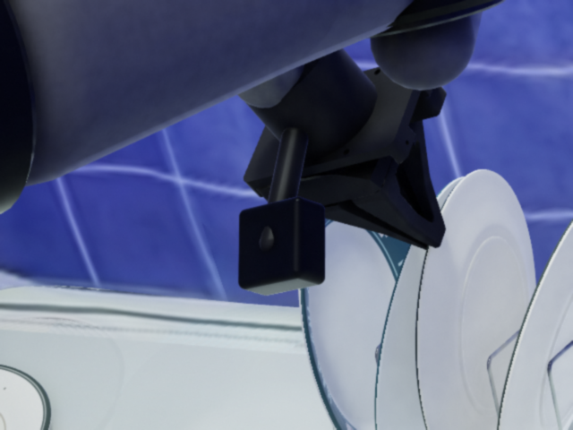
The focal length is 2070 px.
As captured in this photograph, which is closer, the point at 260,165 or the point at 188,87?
the point at 188,87

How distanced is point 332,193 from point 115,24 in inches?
21.38

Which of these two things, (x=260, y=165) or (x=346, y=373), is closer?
(x=260, y=165)

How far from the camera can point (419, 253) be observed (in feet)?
3.807

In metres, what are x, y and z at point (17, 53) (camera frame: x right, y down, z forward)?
(-0.068, -0.041, 0.520)

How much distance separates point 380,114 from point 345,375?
0.737 ft

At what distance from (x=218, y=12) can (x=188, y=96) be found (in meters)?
0.025

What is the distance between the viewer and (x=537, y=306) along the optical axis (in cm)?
111.4

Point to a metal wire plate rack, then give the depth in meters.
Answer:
(568,347), 1.165 meters

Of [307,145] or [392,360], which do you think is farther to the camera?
[392,360]

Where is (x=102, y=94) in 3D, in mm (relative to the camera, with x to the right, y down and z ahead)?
(-49, -32, 545)

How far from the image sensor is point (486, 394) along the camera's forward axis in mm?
1190

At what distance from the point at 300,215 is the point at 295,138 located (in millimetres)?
51

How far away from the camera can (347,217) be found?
1097mm

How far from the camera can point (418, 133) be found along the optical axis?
1.105m

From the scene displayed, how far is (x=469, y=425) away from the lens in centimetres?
117.0

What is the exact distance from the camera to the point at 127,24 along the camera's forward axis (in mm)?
547

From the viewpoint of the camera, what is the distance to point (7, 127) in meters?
0.523
